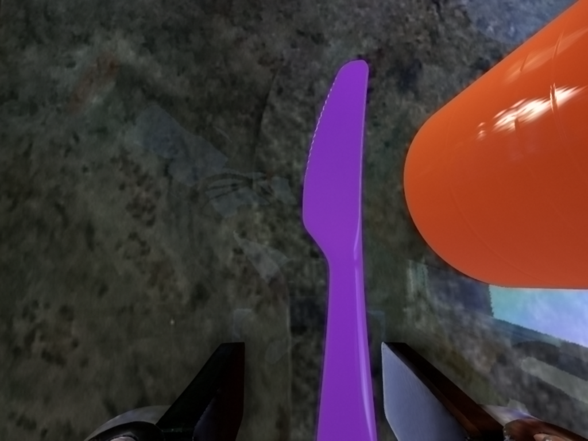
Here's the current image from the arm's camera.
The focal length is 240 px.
Find the distance between pixel (224, 370) and the camera. In centimeters, please. Reply in plain English.

Estimated at 5.6 cm.

Out of the purple utensil at pixel (327, 200) and pixel (401, 351), which one is the farther away? Reply in plain English.

The purple utensil at pixel (327, 200) is the farther one.

Estimate how far pixel (394, 402) lies from the purple utensil at pixel (327, 200) in the physical scene. In centimeters, please. Reply in plain English.

I'd say 6.3 cm.

What's the as-the-crow-flies distance from pixel (224, 370) to pixel (401, 351) (centimeters)? Reply in plain English.

About 4.7 cm.

